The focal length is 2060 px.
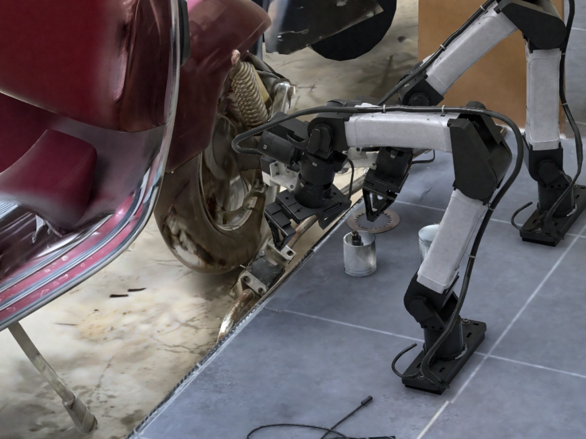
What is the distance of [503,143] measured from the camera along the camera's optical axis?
317.4 cm

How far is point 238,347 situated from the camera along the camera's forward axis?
345.6cm

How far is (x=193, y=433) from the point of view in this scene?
3248mm

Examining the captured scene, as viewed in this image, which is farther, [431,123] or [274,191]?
[274,191]

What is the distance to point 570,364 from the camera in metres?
3.347

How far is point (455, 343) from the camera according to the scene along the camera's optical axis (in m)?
3.328

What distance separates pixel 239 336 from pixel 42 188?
0.434 m

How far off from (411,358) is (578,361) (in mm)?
271

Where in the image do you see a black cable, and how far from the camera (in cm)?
(363, 402), 327.8 cm

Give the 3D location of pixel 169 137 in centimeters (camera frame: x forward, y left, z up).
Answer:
(349.4, 20.9, 13.9)

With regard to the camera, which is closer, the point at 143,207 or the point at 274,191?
the point at 143,207

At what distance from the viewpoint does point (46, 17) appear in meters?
3.513

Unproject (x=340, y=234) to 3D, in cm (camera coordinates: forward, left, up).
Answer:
(376.2, -8.6, -2.8)

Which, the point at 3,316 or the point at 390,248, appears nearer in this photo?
the point at 3,316

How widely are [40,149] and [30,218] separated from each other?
0.622 ft

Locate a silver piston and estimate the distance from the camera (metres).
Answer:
(363, 260), 3.610 metres

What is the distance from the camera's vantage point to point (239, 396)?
3.329 metres

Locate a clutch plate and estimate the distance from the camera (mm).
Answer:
[391, 215], 3806 mm

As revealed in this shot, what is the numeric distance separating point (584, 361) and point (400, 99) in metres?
0.580

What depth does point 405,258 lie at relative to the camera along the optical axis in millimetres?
3674
